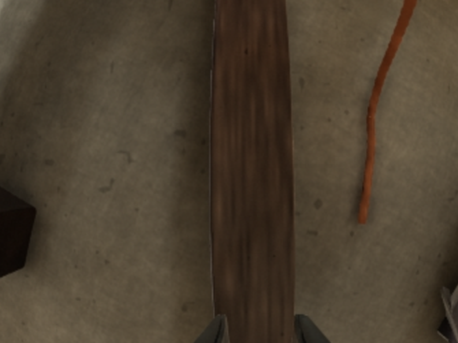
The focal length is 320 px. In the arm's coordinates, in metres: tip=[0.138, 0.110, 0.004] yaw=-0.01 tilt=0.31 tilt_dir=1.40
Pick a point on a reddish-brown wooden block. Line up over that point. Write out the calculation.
Reddish-brown wooden block: at (238, 133)
Going straight down, the gripper lands at: (253, 283)
Offset right in the picture ≈ -0.006 m
Offset up in the picture ≈ 0.070 m
Picture right, in the arm's axes = (cos(yaw), sin(yaw)) = (cos(-0.01), sin(-0.01)) = (1.000, -0.010)
Picture up, in the arm's axes = (-sin(yaw), cos(yaw)) = (0.010, 1.000)
Move = offset right * picture right + offset up * picture up = -0.006 * (1.000, -0.010) + 0.070 * (0.010, 1.000) = (-0.005, 0.070) m
Target = tip + move = (0.138, 0.110) + (-0.005, 0.070) = (0.133, 0.180) m
Distance to move = sqrt((-0.005)^2 + 0.070^2) = 0.070 m
Lined up before moving (within 0.02 m)? 0.070 >= 0.02, so no
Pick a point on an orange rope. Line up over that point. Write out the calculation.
Orange rope: at (390, 52)
Going straight down, the gripper lands at: (253, 283)
Offset right in the picture ≈ 0.073 m
Offset up in the picture ≈ 0.115 m
Picture right, in the arm's axes = (cos(yaw), sin(yaw)) = (cos(-0.01), sin(-0.01)) = (1.000, -0.010)
Picture up, in the arm's axes = (-sin(yaw), cos(yaw)) = (0.010, 1.000)
Move = offset right * picture right + offset up * picture up = 0.073 * (1.000, -0.010) + 0.115 * (0.010, 1.000) = (0.074, 0.114) m
Target = tip + move = (0.138, 0.110) + (0.074, 0.114) = (0.212, 0.224) m
Distance to move = sqrt(0.074^2 + 0.114^2) = 0.136 m
Lined up before moving (within 0.02 m)? 0.136 >= 0.02, so no
